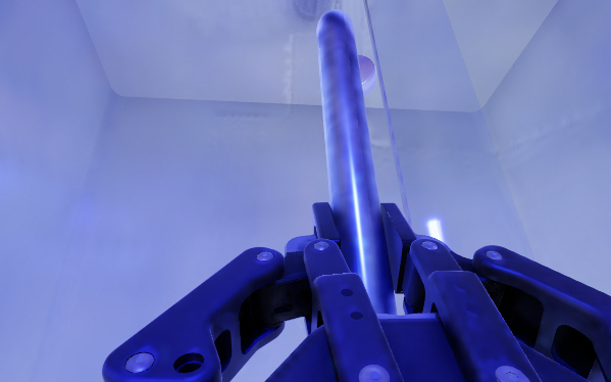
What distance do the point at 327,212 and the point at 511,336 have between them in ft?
0.28

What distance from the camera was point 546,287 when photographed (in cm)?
10.7

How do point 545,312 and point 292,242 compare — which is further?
point 292,242

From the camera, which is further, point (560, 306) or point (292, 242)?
point (292, 242)

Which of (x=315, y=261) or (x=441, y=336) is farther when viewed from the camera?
(x=315, y=261)

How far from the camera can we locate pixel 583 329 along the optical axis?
0.327 ft

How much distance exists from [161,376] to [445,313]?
64 mm

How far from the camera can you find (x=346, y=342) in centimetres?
7.9

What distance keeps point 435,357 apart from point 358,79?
0.14 meters

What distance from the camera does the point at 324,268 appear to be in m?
0.11

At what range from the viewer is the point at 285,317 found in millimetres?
122

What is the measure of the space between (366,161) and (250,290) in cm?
8.3

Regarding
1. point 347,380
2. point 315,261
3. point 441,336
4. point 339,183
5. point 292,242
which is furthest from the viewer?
point 339,183

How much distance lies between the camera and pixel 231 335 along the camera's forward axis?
0.10m

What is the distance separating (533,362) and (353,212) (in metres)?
0.08

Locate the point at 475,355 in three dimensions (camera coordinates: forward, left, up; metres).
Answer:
(0.077, -0.034, -0.033)

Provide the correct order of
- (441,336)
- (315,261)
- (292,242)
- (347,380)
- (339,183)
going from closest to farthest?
(347,380) → (441,336) → (315,261) → (292,242) → (339,183)

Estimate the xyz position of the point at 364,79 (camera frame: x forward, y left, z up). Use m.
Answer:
(0.261, -0.039, 0.073)

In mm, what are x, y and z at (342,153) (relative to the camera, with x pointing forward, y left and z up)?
(170, -16, 16)

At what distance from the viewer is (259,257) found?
118 mm

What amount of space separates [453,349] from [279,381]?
0.128ft

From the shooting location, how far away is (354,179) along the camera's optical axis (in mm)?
162

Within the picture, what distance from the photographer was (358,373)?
72 mm
